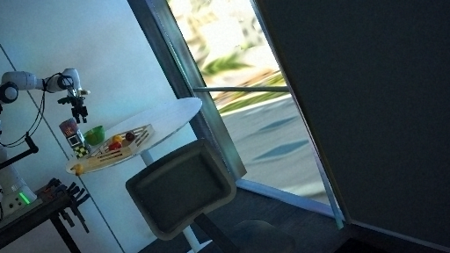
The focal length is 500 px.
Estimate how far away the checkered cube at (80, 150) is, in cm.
318.4
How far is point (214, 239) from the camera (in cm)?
229.7
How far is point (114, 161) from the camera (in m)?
2.664
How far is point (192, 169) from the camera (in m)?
2.415
